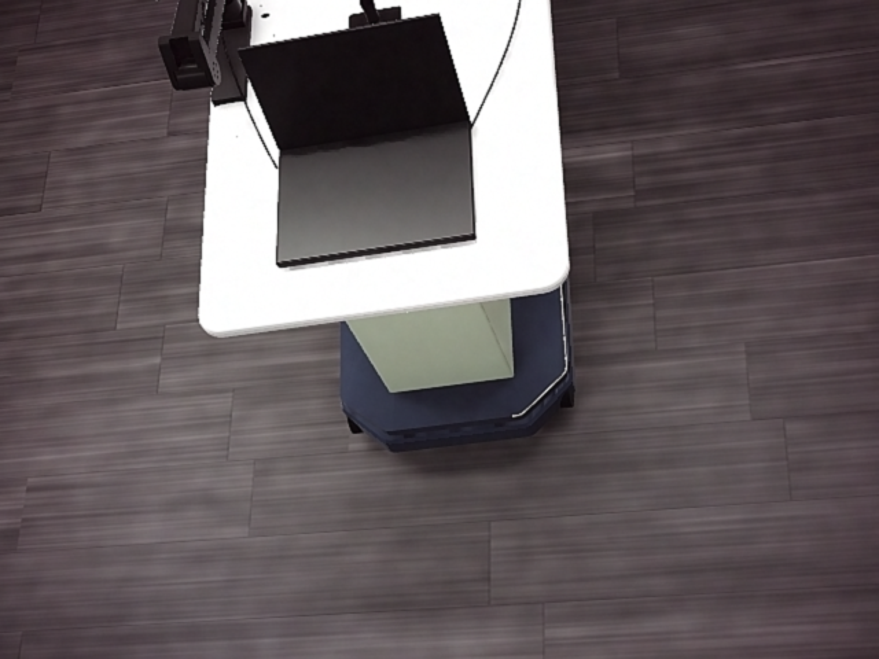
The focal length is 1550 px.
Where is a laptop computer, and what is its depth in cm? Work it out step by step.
Position in the image: (377, 113)
Opposite edges: (343, 29), (383, 253)
Apparent span = sqrt((383 - 343)^2 + (253 - 29)^2) = 228 px
Actual span: about 41.1 cm
Distance from the camera = focal length * actual span / apparent span = 1550 * 41.1 / 228 = 279.4 cm
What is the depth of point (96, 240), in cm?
398.8
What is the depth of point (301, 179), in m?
2.948
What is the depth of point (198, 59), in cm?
291.6
